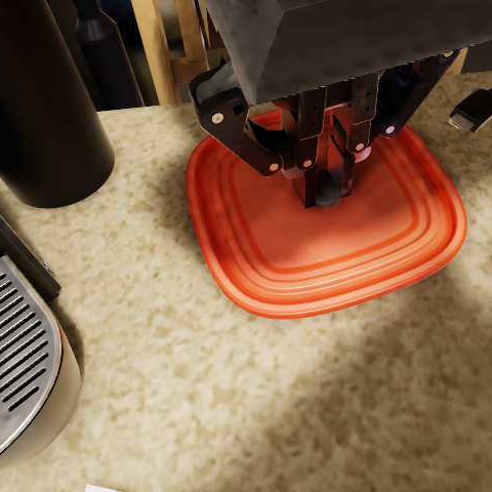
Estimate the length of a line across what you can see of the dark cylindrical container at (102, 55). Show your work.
True size ~ 5.1 cm
Endpoints: (86, 61), (124, 47)
Size in pixels = sqrt((124 - 86)**2 + (61 - 47)**2) = 40 px
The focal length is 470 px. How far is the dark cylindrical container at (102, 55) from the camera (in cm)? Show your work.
Depth = focal length * true size / size in pixels = 470 * 5.1 / 40 = 59.9 cm
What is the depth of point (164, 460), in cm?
21.7
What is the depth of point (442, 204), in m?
0.29
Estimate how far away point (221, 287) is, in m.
0.26
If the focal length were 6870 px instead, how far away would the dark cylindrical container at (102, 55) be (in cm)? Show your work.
Depth = focal length * true size / size in pixels = 6870 * 5.1 / 40 = 875.9 cm
